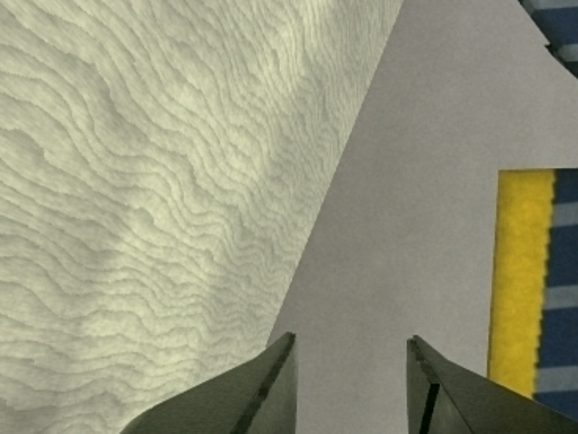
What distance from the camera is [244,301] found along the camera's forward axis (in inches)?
13.42

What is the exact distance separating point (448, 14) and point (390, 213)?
8.36 inches

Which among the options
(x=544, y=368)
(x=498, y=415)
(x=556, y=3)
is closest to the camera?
(x=498, y=415)

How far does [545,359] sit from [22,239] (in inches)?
6.10

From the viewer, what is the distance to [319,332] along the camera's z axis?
2.016ft

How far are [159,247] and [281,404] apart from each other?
0.094 meters

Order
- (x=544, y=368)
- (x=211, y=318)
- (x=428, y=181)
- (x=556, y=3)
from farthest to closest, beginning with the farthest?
1. (x=428, y=181)
2. (x=211, y=318)
3. (x=556, y=3)
4. (x=544, y=368)

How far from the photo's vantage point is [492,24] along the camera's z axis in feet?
2.156

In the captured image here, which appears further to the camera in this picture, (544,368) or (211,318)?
(211,318)

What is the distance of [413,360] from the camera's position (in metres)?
0.162

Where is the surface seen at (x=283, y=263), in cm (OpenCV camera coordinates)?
(-0.3, 2.7, 38.8)

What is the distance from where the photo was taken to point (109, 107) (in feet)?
0.572

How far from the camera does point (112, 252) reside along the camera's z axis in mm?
201

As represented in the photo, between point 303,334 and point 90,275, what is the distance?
1.435 ft

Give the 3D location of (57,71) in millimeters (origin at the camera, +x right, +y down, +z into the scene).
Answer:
(-50, -31, 152)

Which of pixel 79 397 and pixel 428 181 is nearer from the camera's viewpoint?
pixel 79 397

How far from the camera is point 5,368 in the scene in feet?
0.564

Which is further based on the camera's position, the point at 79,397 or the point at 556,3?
the point at 556,3

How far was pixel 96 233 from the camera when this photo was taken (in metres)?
0.189

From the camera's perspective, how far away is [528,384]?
0.690ft

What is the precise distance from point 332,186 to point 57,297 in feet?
1.565

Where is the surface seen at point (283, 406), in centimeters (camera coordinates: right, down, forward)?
(-0.1, 4.3, 15.3)

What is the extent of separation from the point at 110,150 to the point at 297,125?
0.502ft
